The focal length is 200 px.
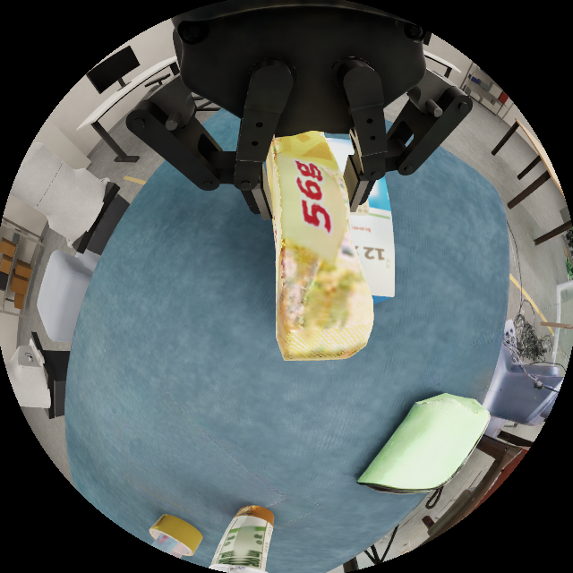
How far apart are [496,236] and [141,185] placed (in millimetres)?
2164

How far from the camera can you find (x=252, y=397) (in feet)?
0.674

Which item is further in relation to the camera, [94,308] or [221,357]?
[94,308]

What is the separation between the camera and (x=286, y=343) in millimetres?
107

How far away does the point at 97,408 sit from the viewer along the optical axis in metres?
0.203

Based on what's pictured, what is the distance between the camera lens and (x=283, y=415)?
0.651ft

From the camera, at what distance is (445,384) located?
188 mm

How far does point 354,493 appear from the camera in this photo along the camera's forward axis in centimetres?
16.1

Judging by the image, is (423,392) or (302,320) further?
(423,392)

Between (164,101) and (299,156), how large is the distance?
88 mm

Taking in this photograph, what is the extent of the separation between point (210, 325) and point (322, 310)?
0.577ft

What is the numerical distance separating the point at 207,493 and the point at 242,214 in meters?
0.423

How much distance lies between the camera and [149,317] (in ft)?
0.767

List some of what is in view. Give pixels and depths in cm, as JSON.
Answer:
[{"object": "light green pouch", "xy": [436, 422], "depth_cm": 14.4}, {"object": "yellow snack packet", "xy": [303, 180], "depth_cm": 10.4}]

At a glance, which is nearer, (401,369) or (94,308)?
(401,369)

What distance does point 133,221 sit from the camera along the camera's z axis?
27.4 cm

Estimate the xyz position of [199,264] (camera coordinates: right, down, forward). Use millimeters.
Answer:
(-114, -29, 245)

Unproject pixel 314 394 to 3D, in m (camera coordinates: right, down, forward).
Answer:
(0.032, 0.121, 0.202)
